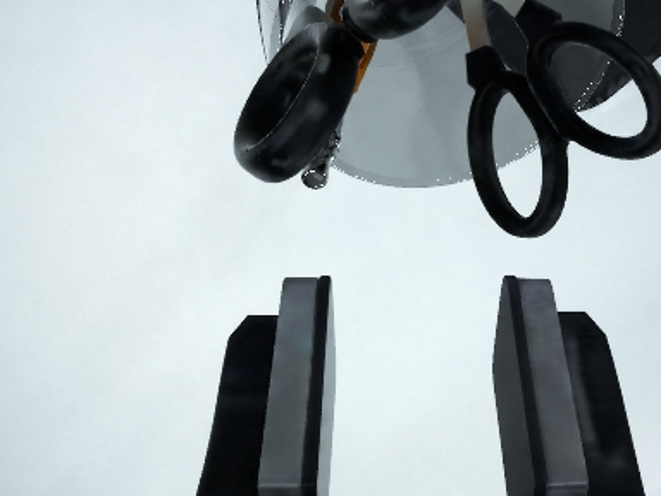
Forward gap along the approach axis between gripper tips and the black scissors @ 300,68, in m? 0.071 m
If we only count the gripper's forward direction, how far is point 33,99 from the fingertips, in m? 0.180 m
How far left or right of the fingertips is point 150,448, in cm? Left by 11.9 cm
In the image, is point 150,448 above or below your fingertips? Below
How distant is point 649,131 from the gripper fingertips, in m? 0.084 m
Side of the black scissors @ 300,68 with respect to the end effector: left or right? Left
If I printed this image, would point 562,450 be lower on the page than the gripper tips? Yes
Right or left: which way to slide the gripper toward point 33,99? Left
